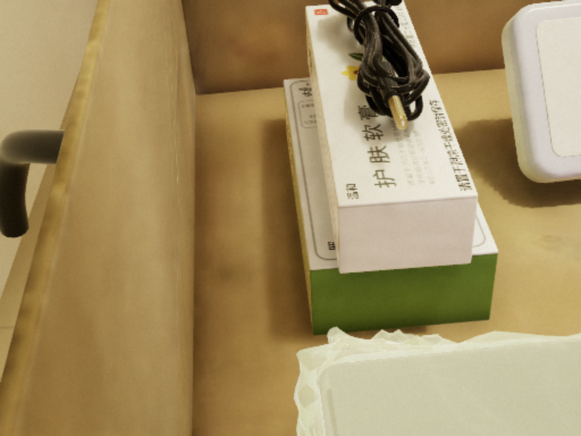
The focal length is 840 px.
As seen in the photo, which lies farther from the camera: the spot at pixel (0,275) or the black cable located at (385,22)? The spot at pixel (0,275)
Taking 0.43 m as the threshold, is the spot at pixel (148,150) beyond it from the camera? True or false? False
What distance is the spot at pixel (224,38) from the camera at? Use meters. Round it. Roughly 0.36 m
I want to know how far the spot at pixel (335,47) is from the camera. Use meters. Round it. Roughly 0.29 m
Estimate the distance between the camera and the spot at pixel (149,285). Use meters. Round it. Roughly 0.17 m
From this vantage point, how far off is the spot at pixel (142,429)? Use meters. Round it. Roughly 0.15 m
